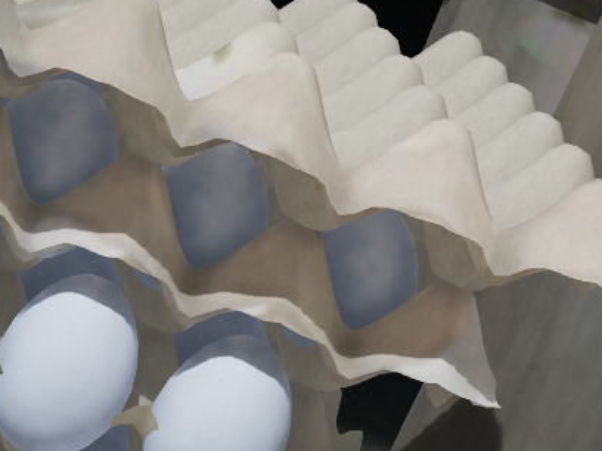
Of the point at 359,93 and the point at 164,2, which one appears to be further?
the point at 164,2

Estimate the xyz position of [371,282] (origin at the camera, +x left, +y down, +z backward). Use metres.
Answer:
(-0.020, 0.017, -1.014)

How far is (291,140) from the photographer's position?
0.956 m

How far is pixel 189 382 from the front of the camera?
3.283ft

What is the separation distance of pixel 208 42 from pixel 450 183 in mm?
115

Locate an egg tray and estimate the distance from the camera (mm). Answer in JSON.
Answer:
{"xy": [438, 106], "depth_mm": 1020}

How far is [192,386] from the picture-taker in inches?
39.35

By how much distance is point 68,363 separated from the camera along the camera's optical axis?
984 millimetres

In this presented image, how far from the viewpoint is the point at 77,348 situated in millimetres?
985

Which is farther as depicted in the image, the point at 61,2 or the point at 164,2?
the point at 164,2

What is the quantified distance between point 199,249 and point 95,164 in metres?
0.039

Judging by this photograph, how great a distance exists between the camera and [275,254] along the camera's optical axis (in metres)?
0.998

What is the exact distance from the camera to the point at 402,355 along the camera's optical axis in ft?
3.291

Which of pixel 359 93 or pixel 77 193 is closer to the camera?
pixel 77 193

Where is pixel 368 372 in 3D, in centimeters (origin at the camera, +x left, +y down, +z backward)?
(-1.9, 4.2, -100.4)

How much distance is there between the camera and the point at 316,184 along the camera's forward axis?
95.8 cm

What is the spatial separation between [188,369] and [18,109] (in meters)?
0.089

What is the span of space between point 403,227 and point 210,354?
7.0cm
